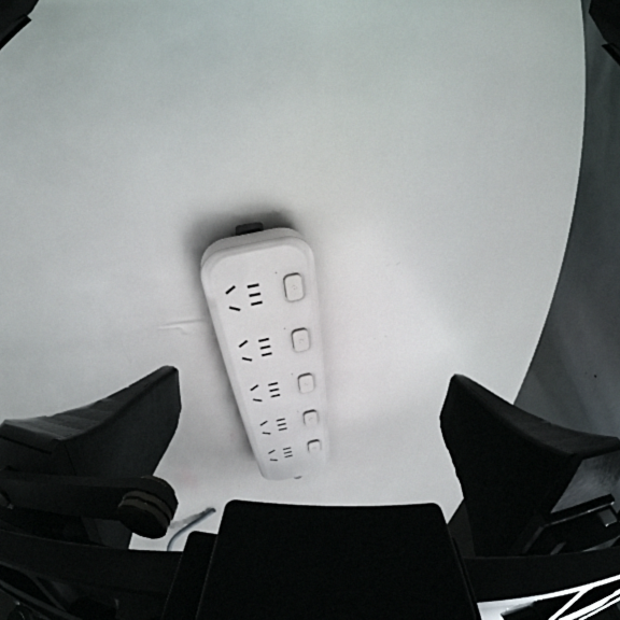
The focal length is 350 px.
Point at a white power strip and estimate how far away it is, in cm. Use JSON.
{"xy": [286, 438], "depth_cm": 29.8}
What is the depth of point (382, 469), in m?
0.415
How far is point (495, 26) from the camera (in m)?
0.175
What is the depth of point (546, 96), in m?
0.209
